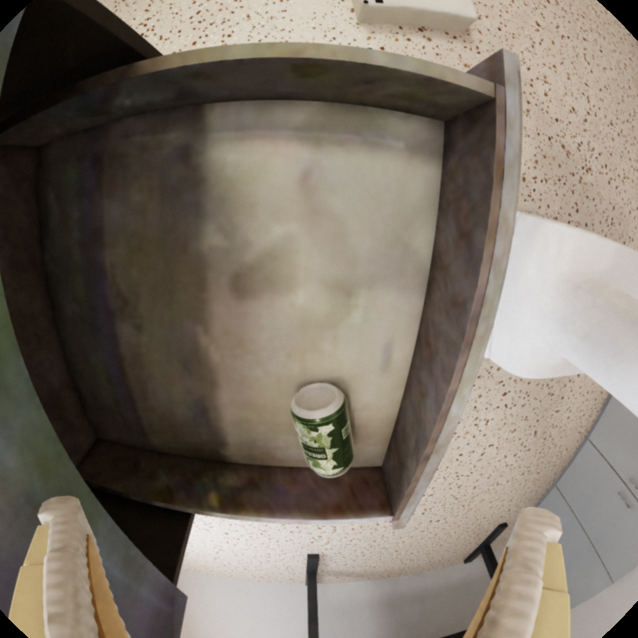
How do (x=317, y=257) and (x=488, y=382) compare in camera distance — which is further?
(x=488, y=382)

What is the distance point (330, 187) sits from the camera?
0.890 feet

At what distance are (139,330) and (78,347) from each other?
12.8 cm

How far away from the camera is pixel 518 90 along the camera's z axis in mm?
148

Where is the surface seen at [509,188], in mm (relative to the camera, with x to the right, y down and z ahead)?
(149, -102, 181)

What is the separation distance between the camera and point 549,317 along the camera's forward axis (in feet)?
1.477

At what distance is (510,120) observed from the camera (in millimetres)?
159

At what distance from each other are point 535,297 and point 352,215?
0.451 metres

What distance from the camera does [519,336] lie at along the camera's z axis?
1.735 ft

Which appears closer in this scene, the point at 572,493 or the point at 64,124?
the point at 64,124

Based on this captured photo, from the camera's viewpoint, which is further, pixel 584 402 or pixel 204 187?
pixel 584 402

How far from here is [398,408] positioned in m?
0.381

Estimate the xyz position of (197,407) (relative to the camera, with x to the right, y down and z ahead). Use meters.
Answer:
(-0.168, 0.123, 0.369)

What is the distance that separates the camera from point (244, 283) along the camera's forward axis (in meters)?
0.306

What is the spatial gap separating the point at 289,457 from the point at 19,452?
0.377 meters

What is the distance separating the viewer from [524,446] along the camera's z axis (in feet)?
3.439

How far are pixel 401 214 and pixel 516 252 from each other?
410 mm
